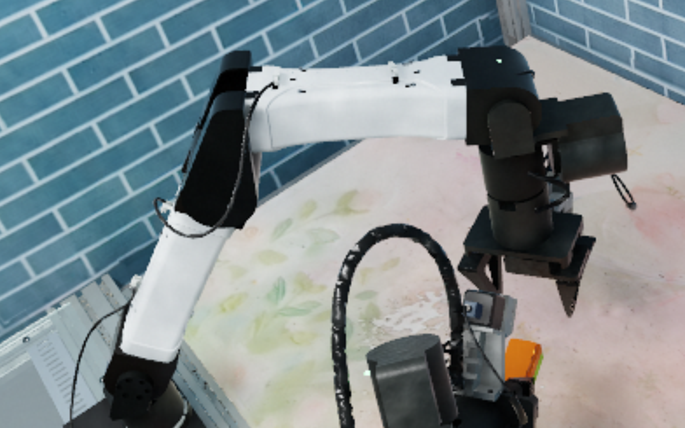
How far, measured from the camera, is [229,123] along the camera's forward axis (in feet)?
2.461

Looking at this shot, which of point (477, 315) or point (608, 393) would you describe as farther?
point (608, 393)

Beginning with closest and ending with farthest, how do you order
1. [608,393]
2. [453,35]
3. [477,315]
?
[477,315]
[608,393]
[453,35]

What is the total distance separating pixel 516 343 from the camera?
0.878 m

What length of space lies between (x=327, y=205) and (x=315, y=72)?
0.509m

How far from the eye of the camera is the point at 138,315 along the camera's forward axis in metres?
0.924

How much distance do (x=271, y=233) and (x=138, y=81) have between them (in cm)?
26.2

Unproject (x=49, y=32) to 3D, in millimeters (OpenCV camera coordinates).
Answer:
(-339, -212, 1110)

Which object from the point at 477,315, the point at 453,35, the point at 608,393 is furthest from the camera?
the point at 453,35

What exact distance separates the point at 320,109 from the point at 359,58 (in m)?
0.623

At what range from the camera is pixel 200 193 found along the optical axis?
79.6 cm

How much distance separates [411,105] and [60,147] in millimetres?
584

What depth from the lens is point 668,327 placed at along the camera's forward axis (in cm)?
97.5

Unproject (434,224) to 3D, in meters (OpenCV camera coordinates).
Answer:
(0.117, 0.013, 1.195)

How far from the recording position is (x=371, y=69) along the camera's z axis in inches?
30.82

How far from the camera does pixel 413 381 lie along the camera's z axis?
26.07 inches

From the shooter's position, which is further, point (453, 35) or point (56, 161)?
point (453, 35)

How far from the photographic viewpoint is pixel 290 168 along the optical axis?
139.4cm

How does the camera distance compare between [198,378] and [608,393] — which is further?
[198,378]

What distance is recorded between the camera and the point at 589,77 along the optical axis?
133.2 centimetres

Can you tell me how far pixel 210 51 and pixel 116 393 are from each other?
0.474 metres

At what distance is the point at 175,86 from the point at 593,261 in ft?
1.886

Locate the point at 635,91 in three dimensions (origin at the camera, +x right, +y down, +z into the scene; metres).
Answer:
(0.412, -0.171, 1.279)
